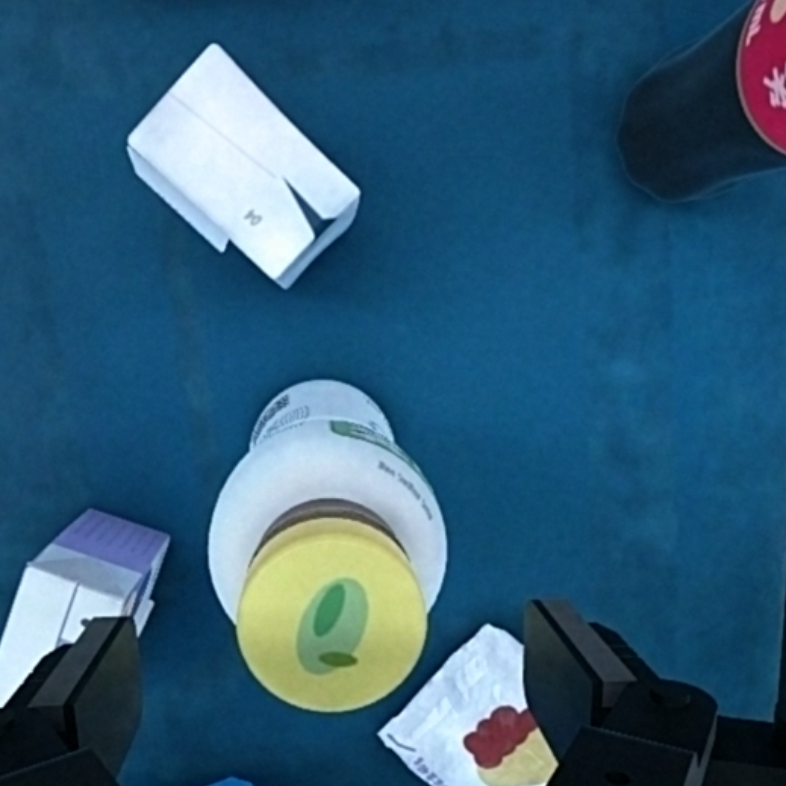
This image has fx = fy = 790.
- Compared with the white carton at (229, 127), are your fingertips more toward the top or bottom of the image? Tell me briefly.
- The fingertips are closer to the bottom edge than the white carton at (229, 127).
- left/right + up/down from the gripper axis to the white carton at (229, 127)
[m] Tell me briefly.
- Go 0.029 m left and 0.119 m up.
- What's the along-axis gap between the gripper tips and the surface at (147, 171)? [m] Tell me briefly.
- 0.124 m.
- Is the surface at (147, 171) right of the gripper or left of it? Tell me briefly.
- Left, as far as I can tell.
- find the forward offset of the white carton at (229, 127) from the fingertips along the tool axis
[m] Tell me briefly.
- 0.126 m forward.
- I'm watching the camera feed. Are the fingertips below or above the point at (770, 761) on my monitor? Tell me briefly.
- In the photo, the fingertips are above the point at (770, 761).
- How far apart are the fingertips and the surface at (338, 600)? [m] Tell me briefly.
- Roughly 0.013 m.
